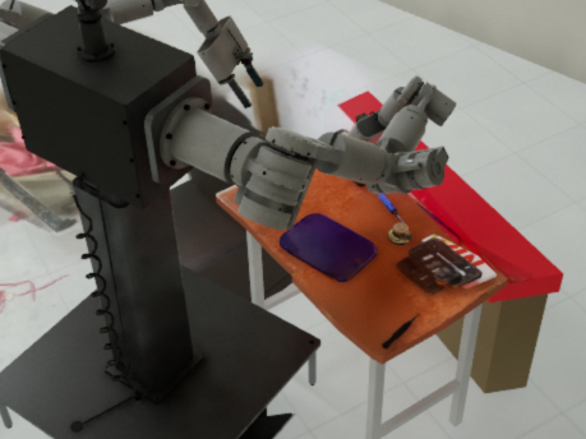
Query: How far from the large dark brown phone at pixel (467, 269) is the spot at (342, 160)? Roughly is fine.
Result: 0.6 metres
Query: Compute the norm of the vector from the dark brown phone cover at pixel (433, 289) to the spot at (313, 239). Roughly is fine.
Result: 0.3 metres
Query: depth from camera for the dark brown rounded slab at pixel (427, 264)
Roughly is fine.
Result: 2.1 metres
